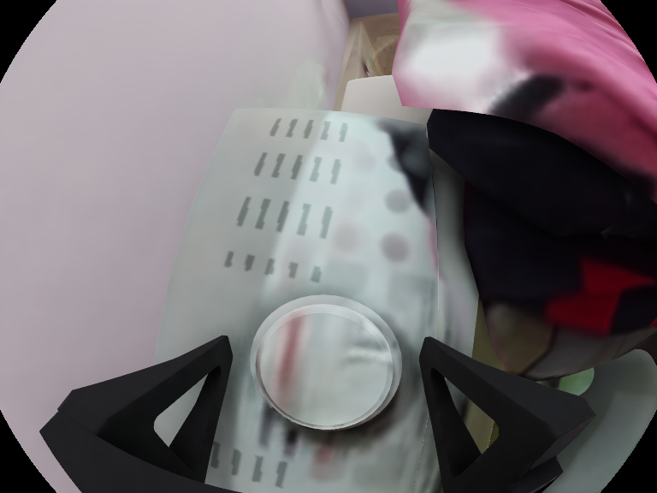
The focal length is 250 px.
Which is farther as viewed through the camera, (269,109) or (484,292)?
(269,109)

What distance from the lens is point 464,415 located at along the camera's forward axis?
9.7 cm

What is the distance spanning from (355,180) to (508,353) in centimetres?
13.2

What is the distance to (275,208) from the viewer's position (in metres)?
0.145

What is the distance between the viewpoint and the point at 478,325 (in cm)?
11.3

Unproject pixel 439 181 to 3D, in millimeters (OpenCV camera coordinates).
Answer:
(72, -43, 150)

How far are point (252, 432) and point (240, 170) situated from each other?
157mm

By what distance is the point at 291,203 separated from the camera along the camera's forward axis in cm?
14.6

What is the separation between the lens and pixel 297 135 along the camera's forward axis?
165 millimetres

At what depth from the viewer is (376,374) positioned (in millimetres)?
86

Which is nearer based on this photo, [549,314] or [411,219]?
[549,314]

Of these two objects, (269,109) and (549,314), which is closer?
(549,314)

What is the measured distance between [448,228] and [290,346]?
4.28 inches

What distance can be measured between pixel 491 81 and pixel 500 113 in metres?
0.014

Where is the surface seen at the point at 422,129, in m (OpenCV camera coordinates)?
(0.070, -0.088, 0.167)

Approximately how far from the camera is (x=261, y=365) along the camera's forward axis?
0.291 feet

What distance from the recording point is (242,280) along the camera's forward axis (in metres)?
0.131

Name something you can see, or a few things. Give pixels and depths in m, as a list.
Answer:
- round white knob [333,373]: 0.087 m
